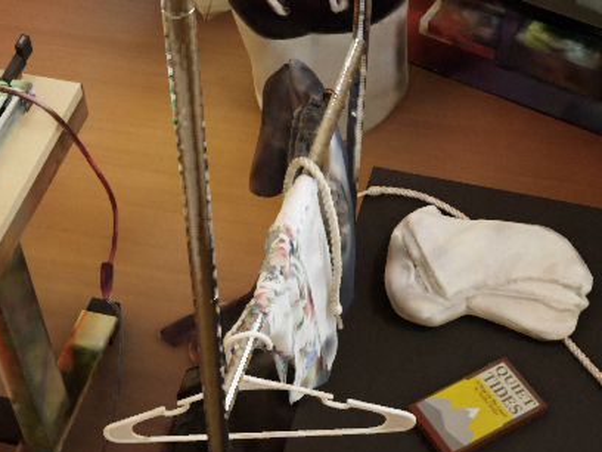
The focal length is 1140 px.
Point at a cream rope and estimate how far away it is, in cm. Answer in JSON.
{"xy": [289, 179], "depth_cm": 159.4}
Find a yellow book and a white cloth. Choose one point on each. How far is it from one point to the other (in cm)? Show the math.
Yellow book: pixel (472, 402), depth: about 174.6 cm
White cloth: pixel (458, 260), depth: about 187.8 cm
Gap across the image: about 21.4 cm
Depth gap = 187.8 - 174.6 = 13.2 cm
Distance = sqrt(gap across the image^2 + depth gap^2) = sqrt(21.4^2 + 13.2^2) = 25.1 cm
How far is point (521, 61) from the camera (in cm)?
285.4
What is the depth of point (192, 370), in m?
2.21
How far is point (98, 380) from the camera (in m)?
2.38
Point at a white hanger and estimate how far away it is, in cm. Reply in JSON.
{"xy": [394, 421], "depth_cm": 150.4}
